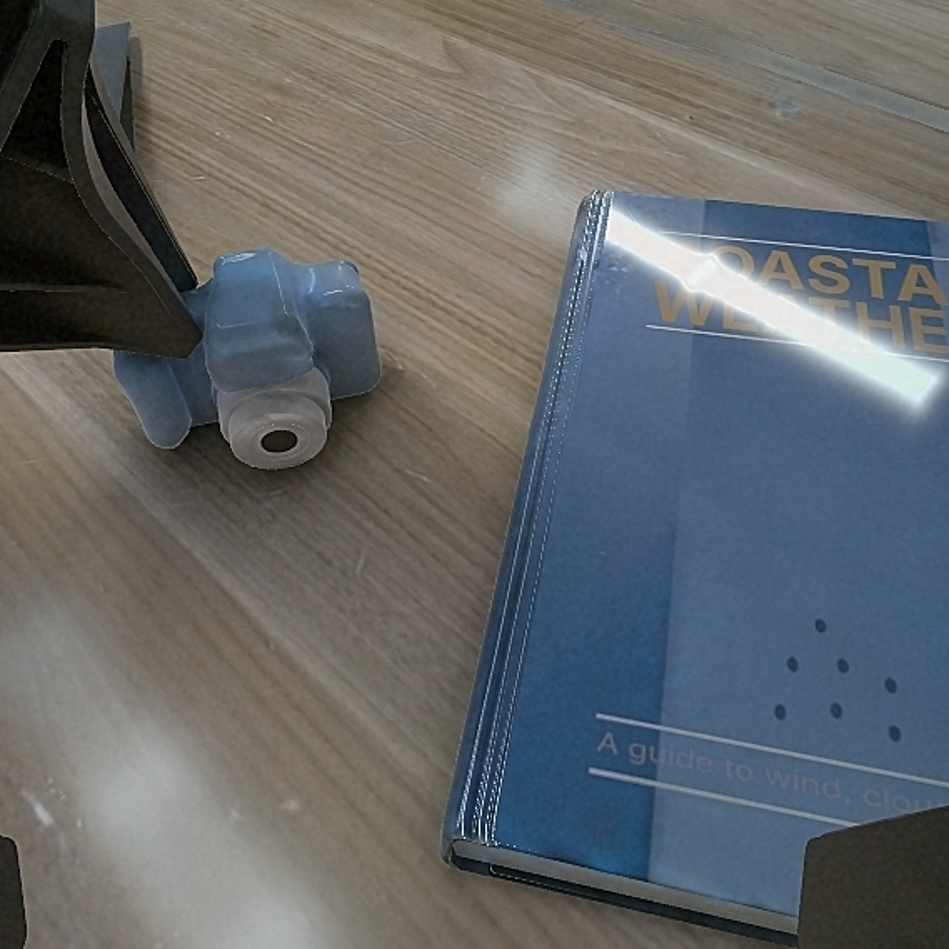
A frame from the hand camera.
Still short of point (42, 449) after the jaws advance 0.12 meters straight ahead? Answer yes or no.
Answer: Yes
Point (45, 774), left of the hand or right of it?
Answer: Left
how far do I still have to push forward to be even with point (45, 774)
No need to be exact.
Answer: 0.14 meters
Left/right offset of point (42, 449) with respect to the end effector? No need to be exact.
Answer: Left 0.14 meters
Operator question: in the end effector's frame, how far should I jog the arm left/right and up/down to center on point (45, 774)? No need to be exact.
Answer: Left 0.11 meters, down 0.08 meters
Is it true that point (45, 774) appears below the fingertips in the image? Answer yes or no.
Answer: No
